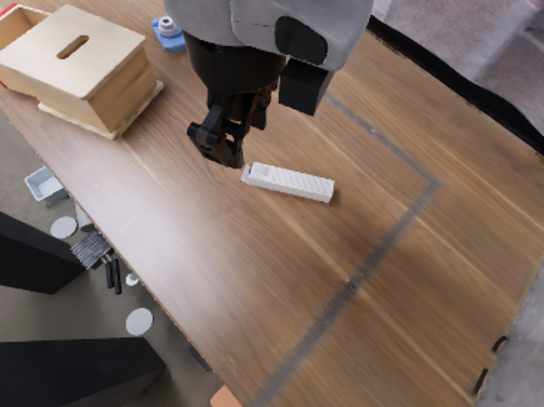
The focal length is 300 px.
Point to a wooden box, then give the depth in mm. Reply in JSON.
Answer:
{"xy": [97, 102], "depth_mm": 487}

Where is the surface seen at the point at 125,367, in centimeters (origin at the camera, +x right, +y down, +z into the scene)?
(-38.1, 43.3, 89.0)

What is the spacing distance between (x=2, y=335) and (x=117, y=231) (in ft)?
3.63

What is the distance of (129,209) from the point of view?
0.51 metres

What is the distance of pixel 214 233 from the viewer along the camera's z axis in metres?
0.50

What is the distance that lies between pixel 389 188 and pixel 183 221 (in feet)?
1.20

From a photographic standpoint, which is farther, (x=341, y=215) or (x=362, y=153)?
(x=362, y=153)

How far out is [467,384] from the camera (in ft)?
1.40

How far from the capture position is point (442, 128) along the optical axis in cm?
60.2

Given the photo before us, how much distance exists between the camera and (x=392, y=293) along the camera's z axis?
1.543ft

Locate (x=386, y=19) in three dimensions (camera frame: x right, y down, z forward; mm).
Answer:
(252, -404, 608)

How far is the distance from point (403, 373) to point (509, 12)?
0.60m

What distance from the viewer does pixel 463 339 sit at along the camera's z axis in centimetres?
44.8

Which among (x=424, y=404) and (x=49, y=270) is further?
(x=49, y=270)

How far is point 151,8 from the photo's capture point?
0.69 m

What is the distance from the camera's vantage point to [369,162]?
560 millimetres

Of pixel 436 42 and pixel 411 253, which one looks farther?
pixel 436 42

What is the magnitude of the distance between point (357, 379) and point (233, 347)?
0.18 metres
